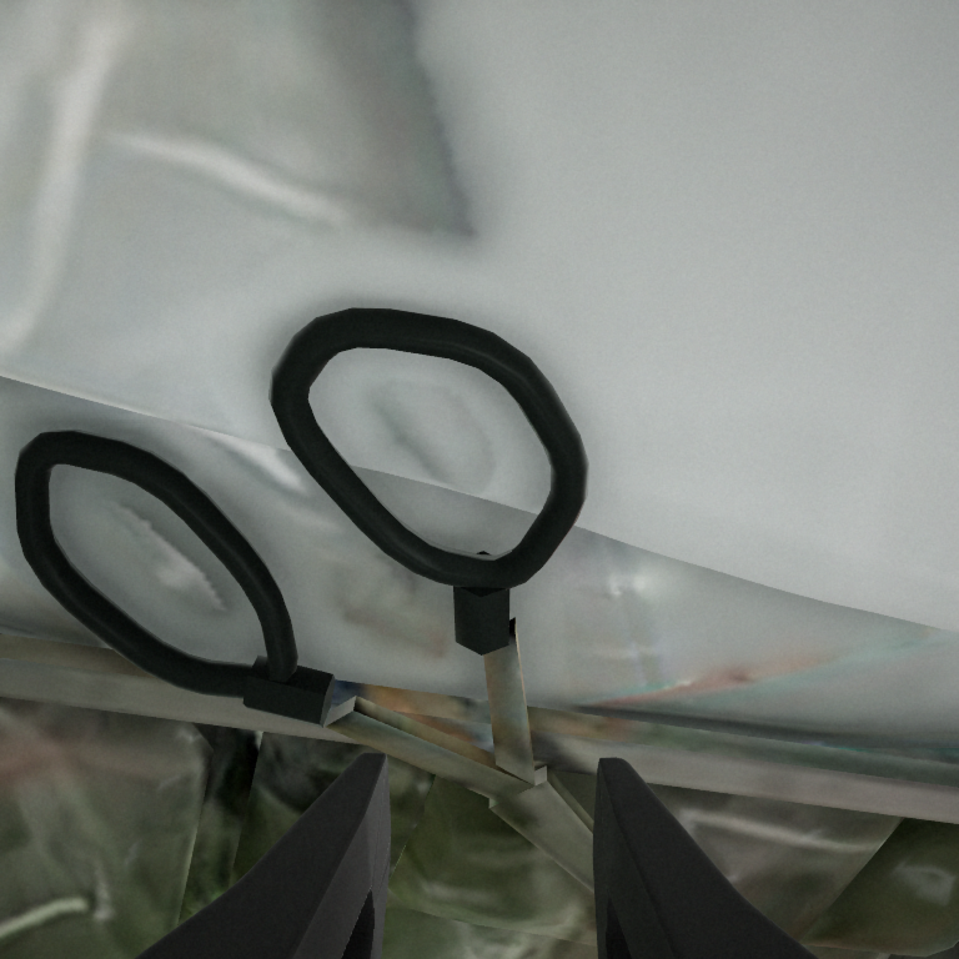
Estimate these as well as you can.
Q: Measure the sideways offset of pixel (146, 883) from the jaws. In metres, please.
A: In the left-right direction, pixel (146, 883) is displaced from the claw by 0.066 metres left.
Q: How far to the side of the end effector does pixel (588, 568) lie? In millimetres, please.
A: Taken left-right from the claw, pixel (588, 568) is located 14 millimetres right.
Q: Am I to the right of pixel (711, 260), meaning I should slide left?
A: no
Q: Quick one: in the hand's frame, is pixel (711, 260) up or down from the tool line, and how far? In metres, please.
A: The gripper's vertical error to pixel (711, 260), expressed in its own frame, is 0.057 metres up.
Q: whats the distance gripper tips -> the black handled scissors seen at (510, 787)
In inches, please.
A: The separation between the fingertips and the black handled scissors seen at (510, 787) measures 1.9 inches.
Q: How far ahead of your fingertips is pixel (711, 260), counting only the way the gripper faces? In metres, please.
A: For the fingertips to be even with pixel (711, 260), the arm must advance 0.026 metres.
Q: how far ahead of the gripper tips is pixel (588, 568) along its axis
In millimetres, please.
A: The along-axis distance from the fingertips to pixel (588, 568) works out to 40 millimetres.
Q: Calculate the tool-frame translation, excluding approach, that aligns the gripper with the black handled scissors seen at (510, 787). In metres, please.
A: To line the gripper up with the black handled scissors seen at (510, 787) in its own frame, it should move 0.002 metres right and 0.031 metres down.
